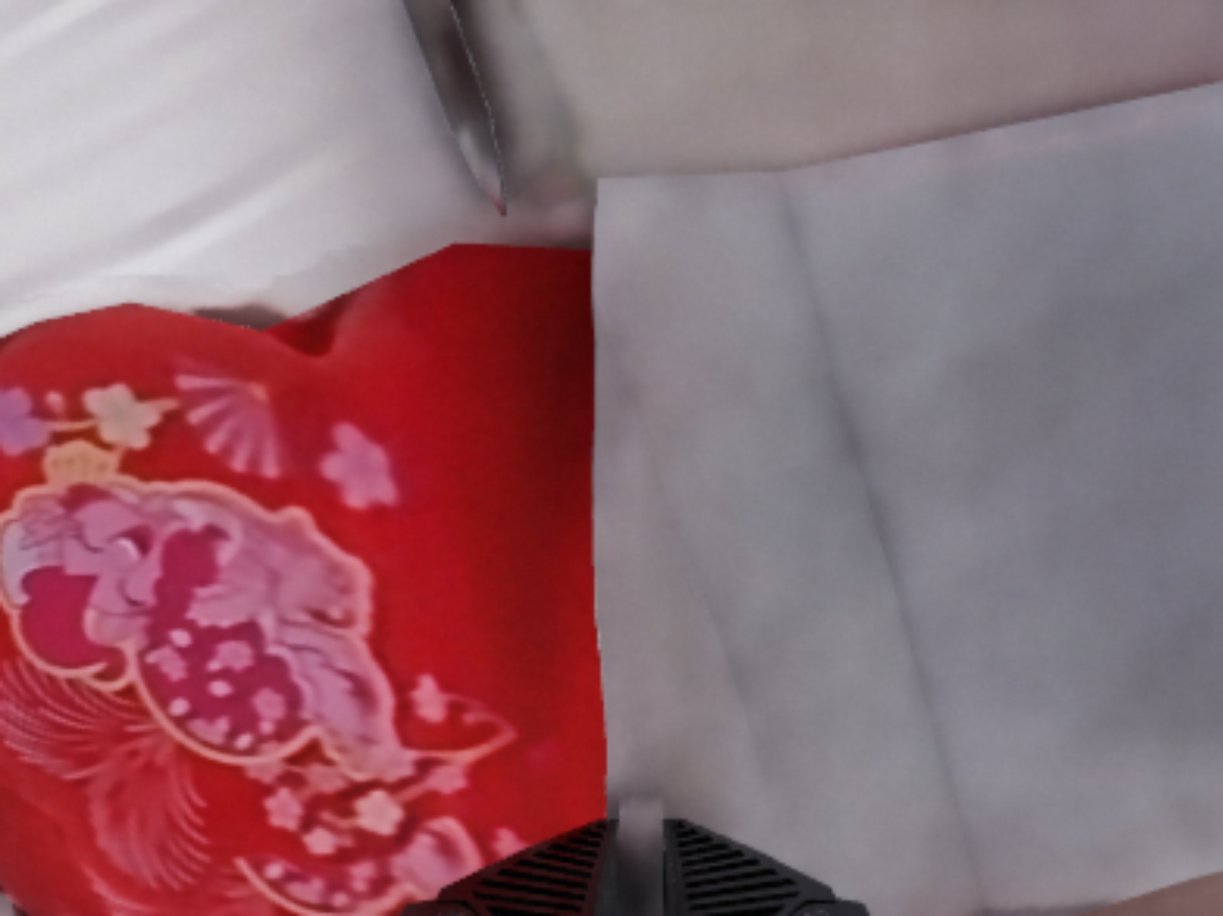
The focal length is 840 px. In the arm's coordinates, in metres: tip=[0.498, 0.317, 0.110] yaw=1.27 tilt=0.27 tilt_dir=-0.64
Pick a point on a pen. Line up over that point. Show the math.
Pen: pixel (458, 85)
Where the gripper would land: (669, 734)
Gap right in the image ≈ -0.049 m
Gap up in the image ≈ 0.164 m
Image right, in the arm's axes = (cos(yaw), sin(yaw)) = (cos(1.27), sin(1.27)) = (0.296, 0.955)
Image up, in the arm's axes = (-sin(yaw), cos(yaw)) = (-0.955, 0.296)
Move = gap right · image right + gap up · image up = -0.049 · (0.296, 0.955) + 0.164 · (-0.955, 0.296) = (-0.171, 0.002) m
New position = tip + move = (0.498, 0.317) + (-0.171, 0.002) = (0.327, 0.319) m
Length of the move = √((-0.171)² + 0.002²) = 0.171 m
Lined up before moving (within 0.02 m)? 0.171 ≥ 0.02, so no
